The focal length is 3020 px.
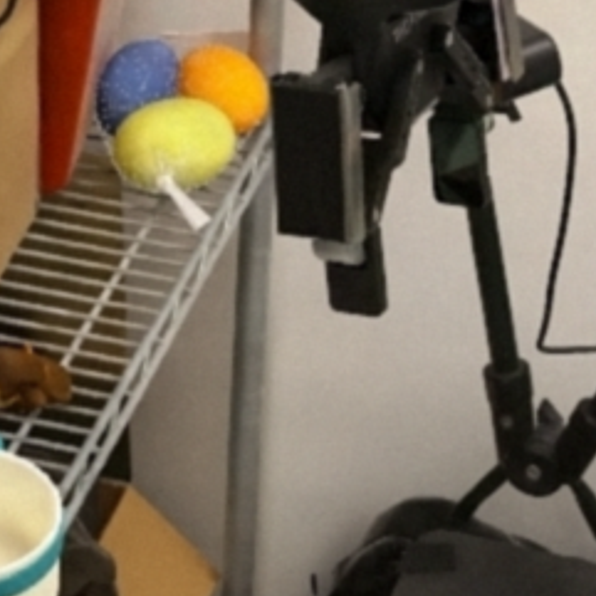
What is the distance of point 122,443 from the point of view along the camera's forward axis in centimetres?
239.7

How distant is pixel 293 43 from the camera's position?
221.5 cm

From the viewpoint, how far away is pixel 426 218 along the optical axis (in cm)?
226.7

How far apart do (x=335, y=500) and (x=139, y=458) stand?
0.162 metres

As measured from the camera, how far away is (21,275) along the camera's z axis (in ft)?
7.699

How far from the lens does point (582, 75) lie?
217.8 centimetres

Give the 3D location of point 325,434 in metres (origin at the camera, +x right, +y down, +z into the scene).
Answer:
(0.021, 0.107, 2.389)

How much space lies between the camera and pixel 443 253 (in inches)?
89.75

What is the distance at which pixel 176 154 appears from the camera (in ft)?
6.636

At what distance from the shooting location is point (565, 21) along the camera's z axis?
2158mm

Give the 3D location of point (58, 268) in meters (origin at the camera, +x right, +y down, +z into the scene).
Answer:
(-0.185, -0.023, 2.336)

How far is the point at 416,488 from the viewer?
239.7 centimetres

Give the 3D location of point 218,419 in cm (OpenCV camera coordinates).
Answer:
(-6.3, 9.6, 240.4)
